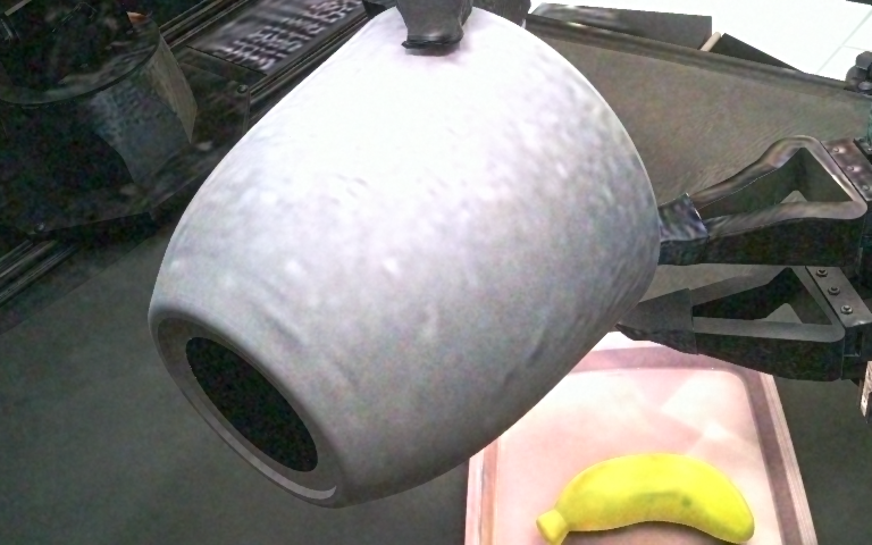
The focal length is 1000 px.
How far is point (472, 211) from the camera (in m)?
0.247
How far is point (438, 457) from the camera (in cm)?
26.0
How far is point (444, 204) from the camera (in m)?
0.245
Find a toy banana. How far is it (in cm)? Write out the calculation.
Location: (627, 481)
Edge pixels: (557, 499), (743, 498)
Apparent size = √((743 − 557)² + (499 − 498)²) = 186 px
Real size ≈ 8.1 cm
Depth = focal length × real size ÷ apparent size = 1000 × 8.1 ÷ 186 = 43.5 cm
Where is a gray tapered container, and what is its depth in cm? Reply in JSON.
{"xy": [495, 253], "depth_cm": 24.8}
